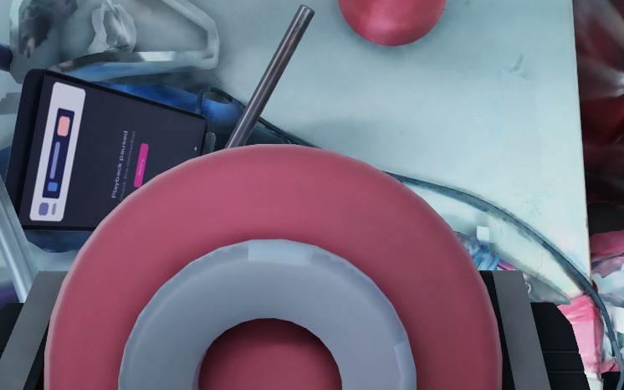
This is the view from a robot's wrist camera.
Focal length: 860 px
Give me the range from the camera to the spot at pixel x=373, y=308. 10.5 cm
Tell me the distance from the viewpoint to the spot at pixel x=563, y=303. 63.5 cm
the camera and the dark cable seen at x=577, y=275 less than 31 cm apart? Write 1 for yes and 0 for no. 0
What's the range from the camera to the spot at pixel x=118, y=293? 11.3 cm
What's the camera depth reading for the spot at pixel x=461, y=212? 64.5 cm
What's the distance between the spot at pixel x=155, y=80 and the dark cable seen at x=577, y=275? 35.3 cm
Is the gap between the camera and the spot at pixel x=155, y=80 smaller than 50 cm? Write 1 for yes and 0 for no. 0
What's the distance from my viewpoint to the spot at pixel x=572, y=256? 63.8 cm
